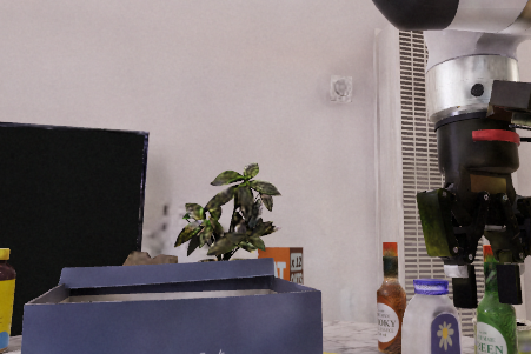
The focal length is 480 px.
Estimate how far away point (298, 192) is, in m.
1.73
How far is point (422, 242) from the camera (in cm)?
167.3
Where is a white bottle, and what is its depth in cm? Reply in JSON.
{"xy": [432, 344], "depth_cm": 52.9}
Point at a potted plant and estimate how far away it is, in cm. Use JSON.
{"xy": [234, 238], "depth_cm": 125.6}
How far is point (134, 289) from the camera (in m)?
0.74
